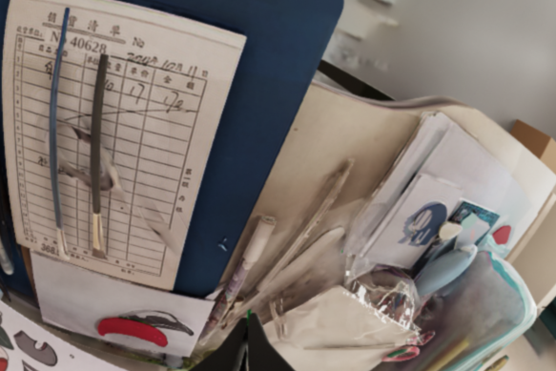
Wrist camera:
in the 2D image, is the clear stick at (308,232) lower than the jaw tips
No
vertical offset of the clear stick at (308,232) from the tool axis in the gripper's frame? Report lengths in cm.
Up 1.8 cm
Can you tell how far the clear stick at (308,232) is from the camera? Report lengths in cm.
~18.7 cm
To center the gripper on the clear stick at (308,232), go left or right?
Right
